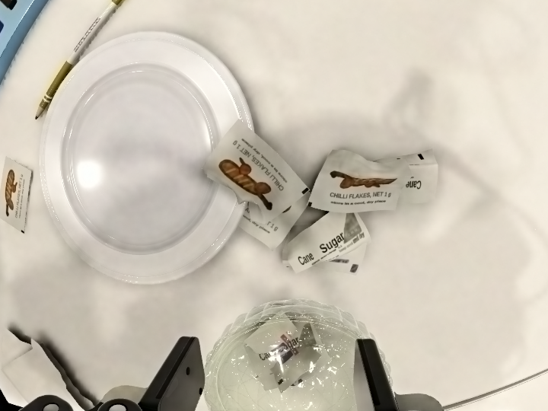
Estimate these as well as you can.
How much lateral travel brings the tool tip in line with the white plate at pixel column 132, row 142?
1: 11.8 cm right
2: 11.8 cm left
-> 2: 11.8 cm left
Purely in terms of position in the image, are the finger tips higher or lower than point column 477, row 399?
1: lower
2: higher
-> 2: higher
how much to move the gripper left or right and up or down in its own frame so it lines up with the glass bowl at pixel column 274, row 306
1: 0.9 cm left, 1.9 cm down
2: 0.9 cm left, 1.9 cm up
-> 1: 0.9 cm left, 1.9 cm down
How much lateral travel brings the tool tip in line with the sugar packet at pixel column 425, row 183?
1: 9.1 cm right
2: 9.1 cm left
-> 1: 9.1 cm right
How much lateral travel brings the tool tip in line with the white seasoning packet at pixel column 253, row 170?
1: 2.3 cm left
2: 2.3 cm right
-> 1: 2.3 cm left
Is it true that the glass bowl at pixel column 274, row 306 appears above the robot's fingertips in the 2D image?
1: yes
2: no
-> 1: yes
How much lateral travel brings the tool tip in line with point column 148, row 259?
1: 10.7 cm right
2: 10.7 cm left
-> 2: 10.7 cm left
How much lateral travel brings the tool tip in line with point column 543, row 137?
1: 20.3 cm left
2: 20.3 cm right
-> 2: 20.3 cm right
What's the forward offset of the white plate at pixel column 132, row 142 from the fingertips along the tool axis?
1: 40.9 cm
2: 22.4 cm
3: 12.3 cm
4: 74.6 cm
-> 3: 12.3 cm
